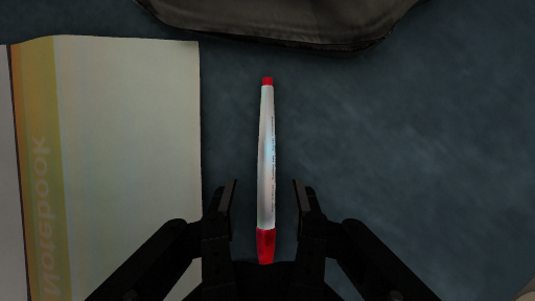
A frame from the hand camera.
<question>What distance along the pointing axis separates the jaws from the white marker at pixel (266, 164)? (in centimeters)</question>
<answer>2.4 cm</answer>
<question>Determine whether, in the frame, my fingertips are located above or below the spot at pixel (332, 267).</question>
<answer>above</answer>
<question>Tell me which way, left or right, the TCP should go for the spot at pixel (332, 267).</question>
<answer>right</answer>
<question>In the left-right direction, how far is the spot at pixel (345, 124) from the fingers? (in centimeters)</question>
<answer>6.2 cm right</answer>
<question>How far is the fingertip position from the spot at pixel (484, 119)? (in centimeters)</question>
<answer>18.0 cm</answer>
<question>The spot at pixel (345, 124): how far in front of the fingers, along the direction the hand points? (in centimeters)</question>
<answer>4.7 cm</answer>
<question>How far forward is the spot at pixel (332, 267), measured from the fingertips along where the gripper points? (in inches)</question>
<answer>0.3 in</answer>
